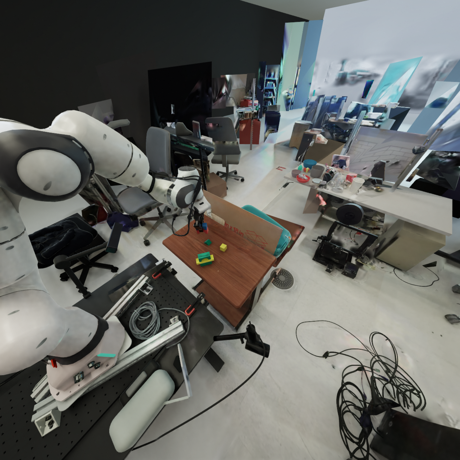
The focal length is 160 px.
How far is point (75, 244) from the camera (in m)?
1.27
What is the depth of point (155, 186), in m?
0.61
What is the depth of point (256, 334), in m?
0.44
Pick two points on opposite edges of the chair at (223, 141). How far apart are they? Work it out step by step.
Physical size ≈ 94.9 cm
Endpoints: (219, 116), (229, 176)
Size in the image = √((229 - 219)² + (176 - 116)²) = 61 px
